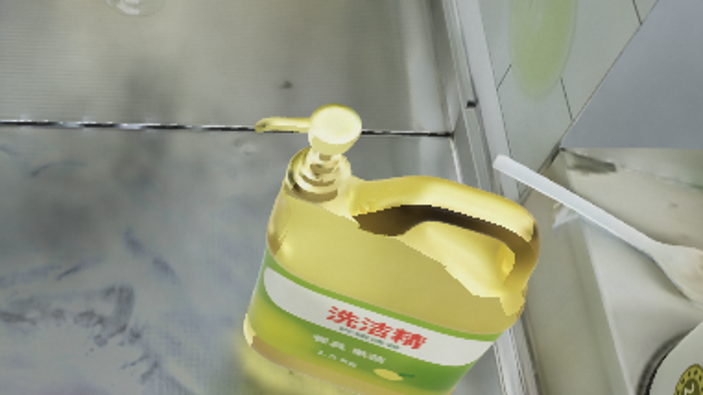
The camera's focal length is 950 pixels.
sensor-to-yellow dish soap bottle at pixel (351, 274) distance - 54.1 cm
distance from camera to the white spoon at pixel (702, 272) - 58.8 cm
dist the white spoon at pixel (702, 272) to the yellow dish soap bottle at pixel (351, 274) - 22.3 cm
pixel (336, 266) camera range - 54.0 cm
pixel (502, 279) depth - 54.4 cm
